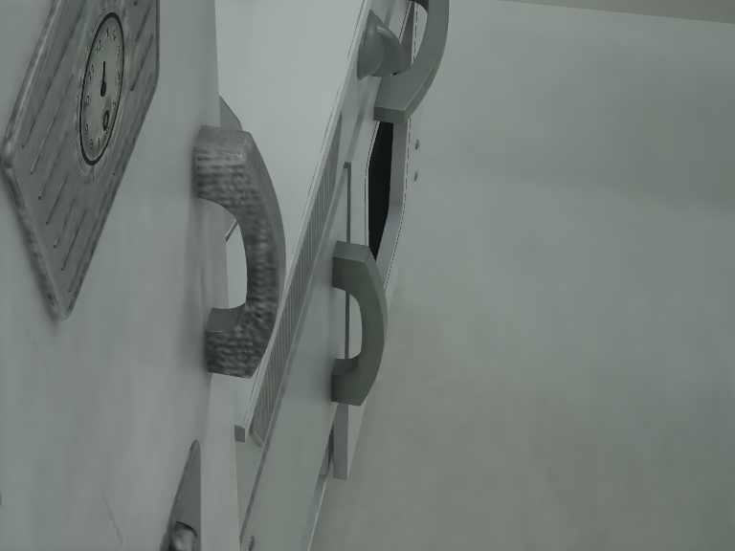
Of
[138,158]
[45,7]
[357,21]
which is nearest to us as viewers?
[45,7]

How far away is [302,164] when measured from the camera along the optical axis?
3.418 ft

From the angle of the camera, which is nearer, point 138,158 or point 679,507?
point 138,158

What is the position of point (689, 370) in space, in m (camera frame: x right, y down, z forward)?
(0.225, 0.066, 1.564)

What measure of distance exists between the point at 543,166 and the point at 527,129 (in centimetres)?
4.0

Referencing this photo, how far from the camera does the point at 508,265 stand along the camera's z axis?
162.1 cm

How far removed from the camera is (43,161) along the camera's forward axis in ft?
1.84

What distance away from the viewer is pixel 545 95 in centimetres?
173.4

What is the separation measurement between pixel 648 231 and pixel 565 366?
144 millimetres

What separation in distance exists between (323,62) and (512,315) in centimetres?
53.8

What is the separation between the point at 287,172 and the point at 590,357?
57.4cm

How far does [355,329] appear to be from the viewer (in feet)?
4.29

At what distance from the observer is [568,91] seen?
173.7 cm

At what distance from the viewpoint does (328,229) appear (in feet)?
3.73

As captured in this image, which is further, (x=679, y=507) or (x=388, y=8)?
(x=679, y=507)

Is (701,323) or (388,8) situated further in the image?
(701,323)

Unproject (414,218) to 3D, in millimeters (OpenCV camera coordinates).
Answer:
(35, -42, 1648)

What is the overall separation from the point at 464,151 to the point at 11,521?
3.676 feet

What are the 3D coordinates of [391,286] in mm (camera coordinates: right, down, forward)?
(16, 7, 1476)

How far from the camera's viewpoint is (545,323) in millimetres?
1587

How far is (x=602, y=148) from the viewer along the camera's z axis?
1.70 meters

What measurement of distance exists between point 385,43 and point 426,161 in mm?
534

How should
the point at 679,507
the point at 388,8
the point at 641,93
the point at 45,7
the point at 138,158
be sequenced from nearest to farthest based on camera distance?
the point at 45,7, the point at 138,158, the point at 388,8, the point at 679,507, the point at 641,93
